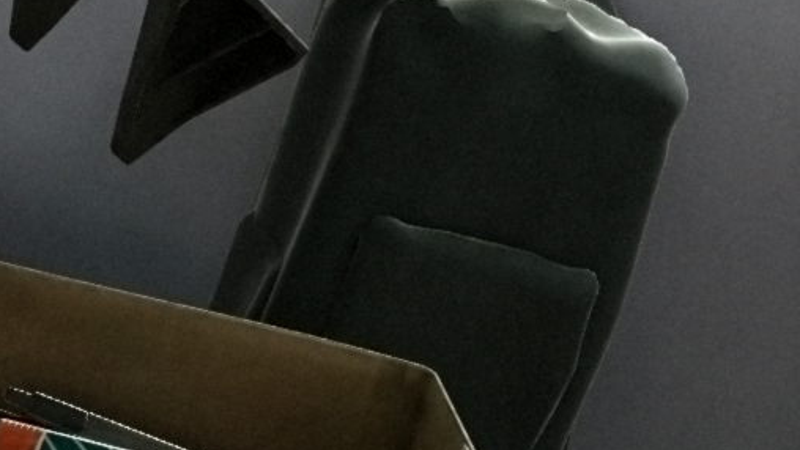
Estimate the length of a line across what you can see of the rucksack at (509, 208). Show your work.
Actual size ≈ 32.4 cm
Edge pixels: (280, 125), (637, 255)
Size in pixels = √((637 - 280)² + (255 - 125)²) = 380 px
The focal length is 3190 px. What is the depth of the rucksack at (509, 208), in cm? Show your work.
Depth = focal length × actual size / size in pixels = 3190 × 32.4 / 380 = 272.0 cm
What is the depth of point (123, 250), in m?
3.02
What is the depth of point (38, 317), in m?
1.18
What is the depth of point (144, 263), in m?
3.01
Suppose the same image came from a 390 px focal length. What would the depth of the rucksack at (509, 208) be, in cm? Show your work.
Depth = focal length × actual size / size in pixels = 390 × 32.4 / 380 = 33.3 cm
